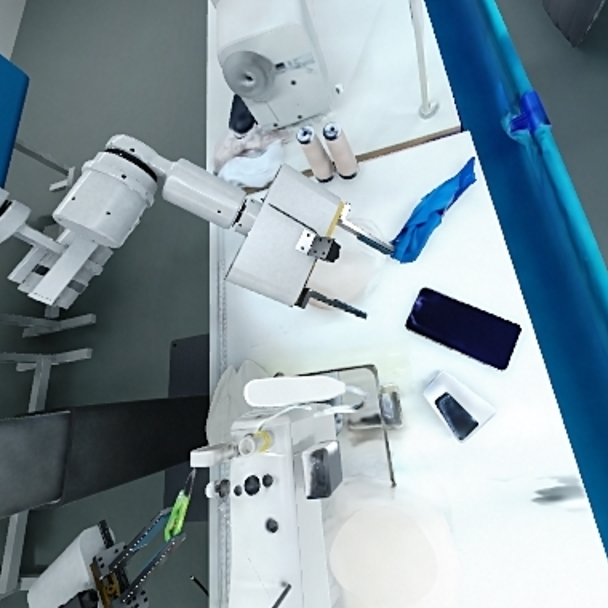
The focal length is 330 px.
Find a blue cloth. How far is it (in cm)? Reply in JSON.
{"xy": [453, 188], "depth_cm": 55.0}
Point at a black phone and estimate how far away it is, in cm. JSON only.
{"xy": [460, 324], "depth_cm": 49.7}
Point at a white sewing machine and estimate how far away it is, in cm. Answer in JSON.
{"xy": [276, 536], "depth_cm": 29.1}
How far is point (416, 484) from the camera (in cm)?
46.2
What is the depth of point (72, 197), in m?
0.304
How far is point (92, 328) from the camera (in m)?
1.689
